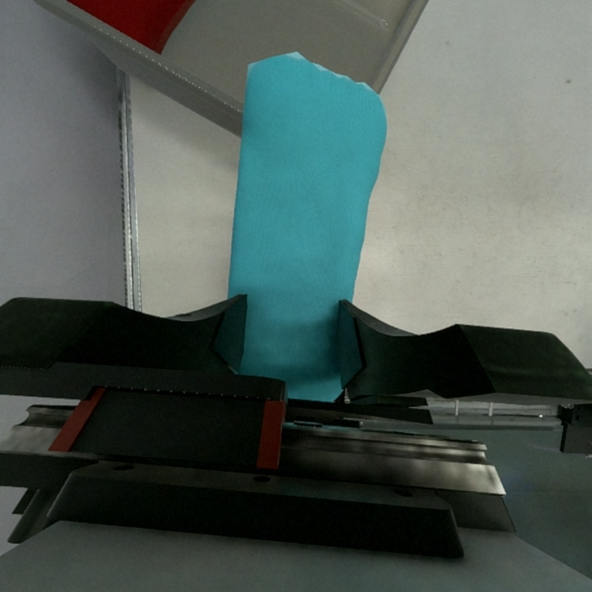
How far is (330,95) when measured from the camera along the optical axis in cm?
10.1

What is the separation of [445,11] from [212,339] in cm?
57.4

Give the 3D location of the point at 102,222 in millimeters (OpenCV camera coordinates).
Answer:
(-337, -128, 300)

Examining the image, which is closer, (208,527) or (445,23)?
(208,527)

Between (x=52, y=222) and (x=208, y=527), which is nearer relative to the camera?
(x=208, y=527)

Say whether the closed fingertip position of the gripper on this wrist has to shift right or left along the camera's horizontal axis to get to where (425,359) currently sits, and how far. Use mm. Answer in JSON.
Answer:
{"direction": "right", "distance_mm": 36}

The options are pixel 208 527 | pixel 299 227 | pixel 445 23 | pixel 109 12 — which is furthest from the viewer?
pixel 445 23

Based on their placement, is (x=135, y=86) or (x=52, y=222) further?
(x=135, y=86)

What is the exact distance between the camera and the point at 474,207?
11.57 inches

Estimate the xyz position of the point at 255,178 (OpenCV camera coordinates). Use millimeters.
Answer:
(-27, -80, 117)

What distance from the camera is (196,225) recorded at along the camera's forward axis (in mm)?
291

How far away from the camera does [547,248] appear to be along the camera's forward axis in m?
0.30

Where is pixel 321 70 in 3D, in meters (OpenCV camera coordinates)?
(0.015, -0.132, 0.101)

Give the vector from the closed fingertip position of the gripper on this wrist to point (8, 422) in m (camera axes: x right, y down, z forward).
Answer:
(-0.340, 0.155, 0.062)

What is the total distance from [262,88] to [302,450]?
0.528ft

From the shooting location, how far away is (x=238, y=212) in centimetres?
12.3

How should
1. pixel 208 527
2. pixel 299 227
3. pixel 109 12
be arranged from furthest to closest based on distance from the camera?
pixel 109 12, pixel 299 227, pixel 208 527

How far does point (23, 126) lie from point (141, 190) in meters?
0.11

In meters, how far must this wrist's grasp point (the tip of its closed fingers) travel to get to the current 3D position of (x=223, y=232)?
0.22

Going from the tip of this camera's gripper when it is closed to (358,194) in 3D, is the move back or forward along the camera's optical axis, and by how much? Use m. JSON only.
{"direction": "back", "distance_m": 0.024}

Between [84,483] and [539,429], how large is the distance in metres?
0.62

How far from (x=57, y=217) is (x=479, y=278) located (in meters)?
0.67

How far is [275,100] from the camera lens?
9.8 cm

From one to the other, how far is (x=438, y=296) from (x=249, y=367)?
34.1 centimetres

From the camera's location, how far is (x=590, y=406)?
308 mm

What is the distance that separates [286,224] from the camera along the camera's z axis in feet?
0.41

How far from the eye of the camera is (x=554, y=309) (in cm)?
30.9
